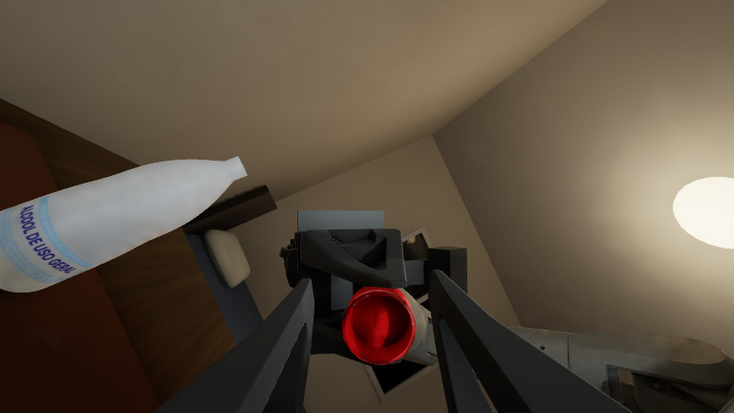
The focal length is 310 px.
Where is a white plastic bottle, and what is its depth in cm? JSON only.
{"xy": [132, 200], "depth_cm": 30.1}
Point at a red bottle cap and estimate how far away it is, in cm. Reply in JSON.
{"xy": [382, 314], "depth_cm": 14.3}
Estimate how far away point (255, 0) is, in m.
0.48
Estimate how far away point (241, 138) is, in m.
0.98
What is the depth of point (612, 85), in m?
1.48
